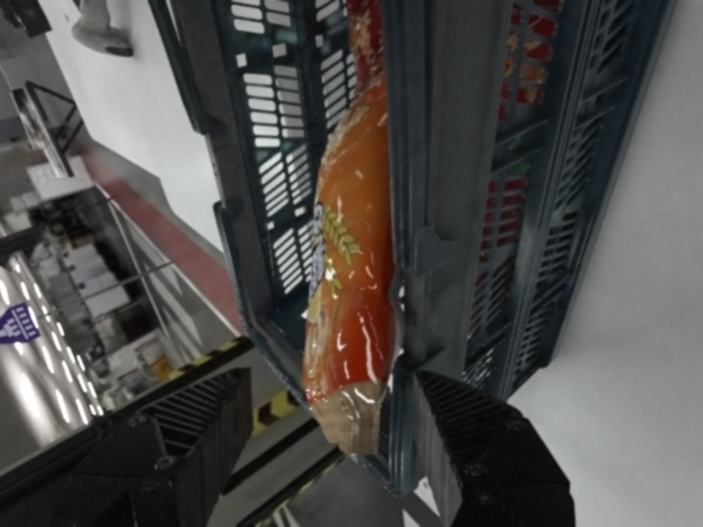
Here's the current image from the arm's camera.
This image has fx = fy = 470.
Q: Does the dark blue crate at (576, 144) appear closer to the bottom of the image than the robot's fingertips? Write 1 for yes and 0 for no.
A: 0
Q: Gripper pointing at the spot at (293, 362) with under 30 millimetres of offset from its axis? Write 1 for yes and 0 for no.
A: 0
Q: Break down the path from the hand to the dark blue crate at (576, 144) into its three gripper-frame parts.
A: 116 millimetres to the right / 100 millimetres up / 61 millimetres forward
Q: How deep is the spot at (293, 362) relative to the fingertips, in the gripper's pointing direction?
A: ~173 millimetres
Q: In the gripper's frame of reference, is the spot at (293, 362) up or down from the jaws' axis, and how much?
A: 56 millimetres down
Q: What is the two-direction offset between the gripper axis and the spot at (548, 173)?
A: 94 millimetres to the right / 86 millimetres up
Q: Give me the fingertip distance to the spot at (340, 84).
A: ~247 millimetres
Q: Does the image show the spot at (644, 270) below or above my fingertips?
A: above
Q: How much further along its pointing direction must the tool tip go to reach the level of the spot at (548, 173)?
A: ~37 millimetres
